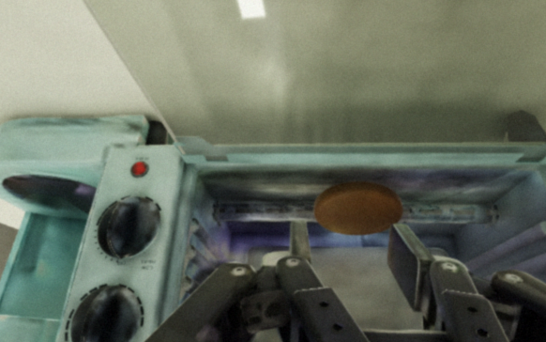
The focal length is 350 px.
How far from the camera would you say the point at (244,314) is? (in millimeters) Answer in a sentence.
Its depth is about 115 mm.
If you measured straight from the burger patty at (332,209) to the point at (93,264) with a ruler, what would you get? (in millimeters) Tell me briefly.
Estimated: 165 mm.
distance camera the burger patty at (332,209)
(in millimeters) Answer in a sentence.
The burger patty at (332,209) sits about 268 mm away.
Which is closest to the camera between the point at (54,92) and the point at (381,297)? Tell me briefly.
The point at (54,92).
